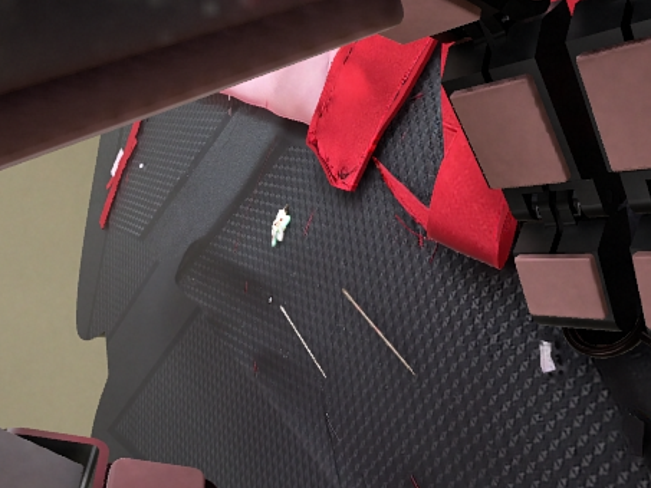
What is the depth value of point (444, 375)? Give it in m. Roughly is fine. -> Somewhere near 0.24m.
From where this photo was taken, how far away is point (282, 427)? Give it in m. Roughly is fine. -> The depth is 0.32m.
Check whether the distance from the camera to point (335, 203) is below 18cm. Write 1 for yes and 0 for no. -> 0
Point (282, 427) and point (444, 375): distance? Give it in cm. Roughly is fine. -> About 11cm apart.
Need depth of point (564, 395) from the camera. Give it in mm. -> 203mm.
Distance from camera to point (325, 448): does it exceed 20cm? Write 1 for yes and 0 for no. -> 1
